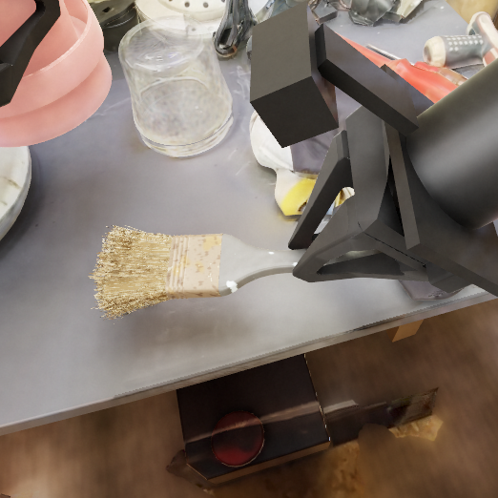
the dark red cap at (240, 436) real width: 7 cm
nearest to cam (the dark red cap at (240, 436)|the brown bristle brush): The brown bristle brush
